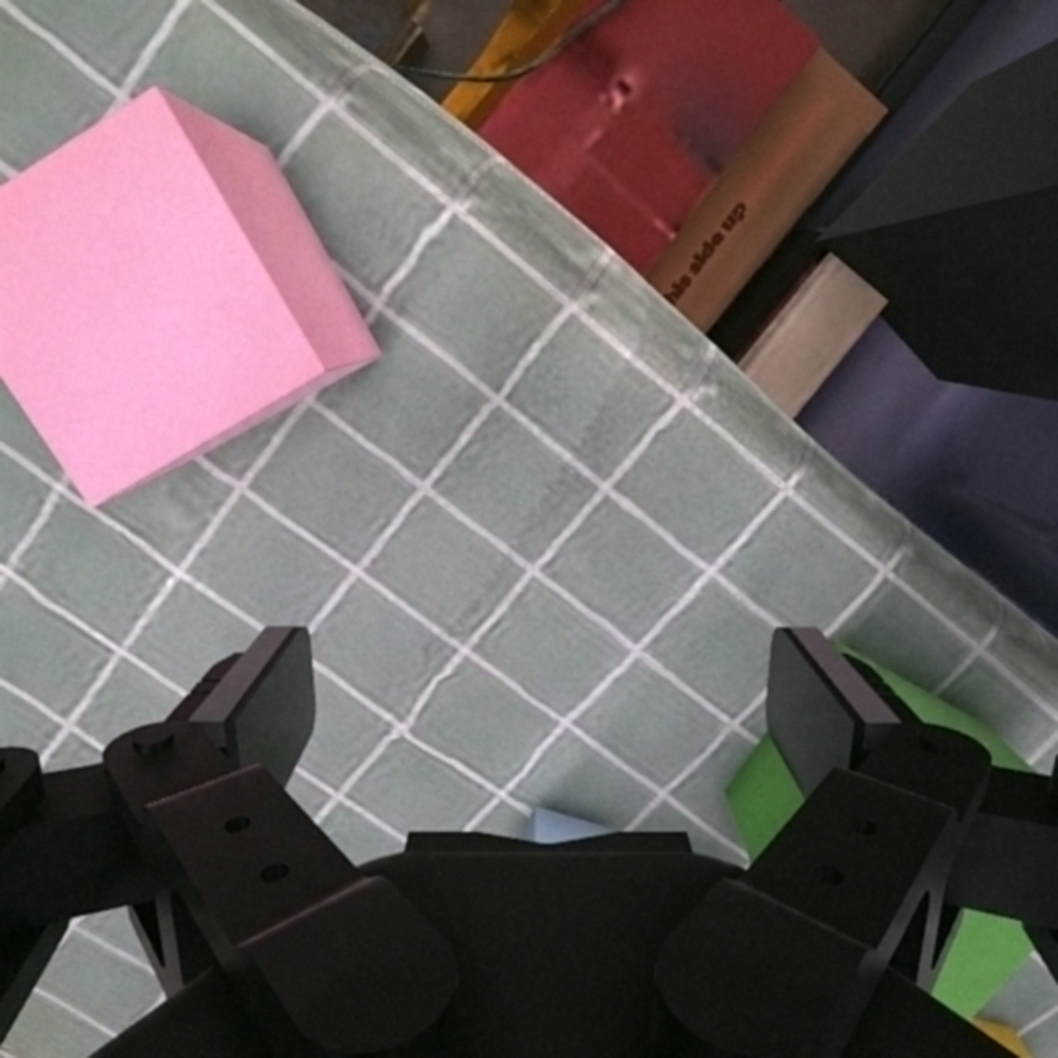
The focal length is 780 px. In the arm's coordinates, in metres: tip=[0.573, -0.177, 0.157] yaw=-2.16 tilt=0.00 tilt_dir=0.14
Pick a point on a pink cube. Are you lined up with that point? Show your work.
Pink cube: pixel (220, 300)
Where the gripper would land: (537, 509)
Offset right in the image ≈ -0.074 m
Offset up in the image ≈ 0.067 m
Image right, in the arm's axes = (cos(yaw), sin(yaw)) = (cos(-2.16), sin(-2.16)) = (-0.556, -0.831)
Image up, in the arm's axes = (-sin(yaw), cos(yaw)) = (0.831, -0.556)
Move = offset right × image right + offset up × image up = -0.074 × (-0.556, -0.831) + 0.067 × (0.831, -0.556) = (0.097, 0.024) m
New position = tip + move = (0.573, -0.177) + (0.097, 0.024) = (0.670, -0.153) m
Distance to move = √(0.097² + 0.024²) = 0.100 m
Lined up (within 0.02 m)? 0.100 ≥ 0.02, so no
